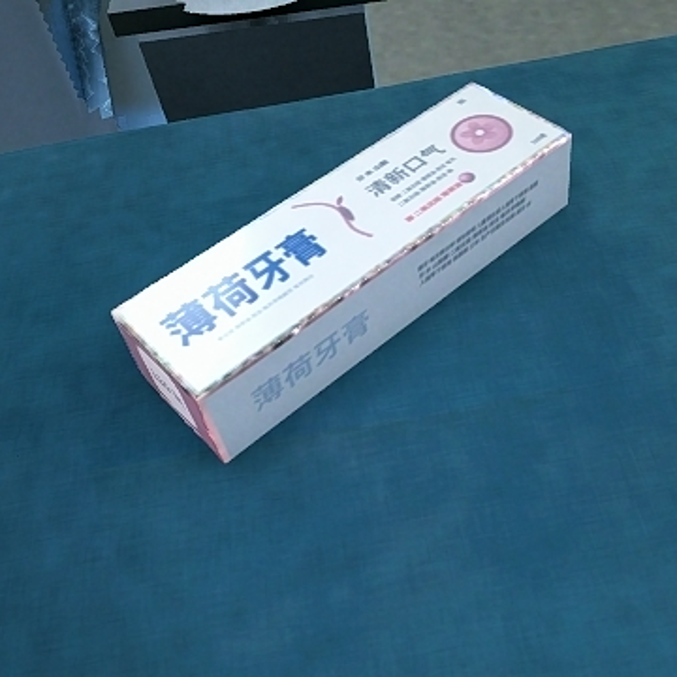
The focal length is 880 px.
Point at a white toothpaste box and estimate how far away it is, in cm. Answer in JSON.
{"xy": [258, 346], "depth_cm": 31.0}
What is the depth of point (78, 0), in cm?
68.9
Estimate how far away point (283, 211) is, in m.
0.356
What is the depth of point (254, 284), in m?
0.330
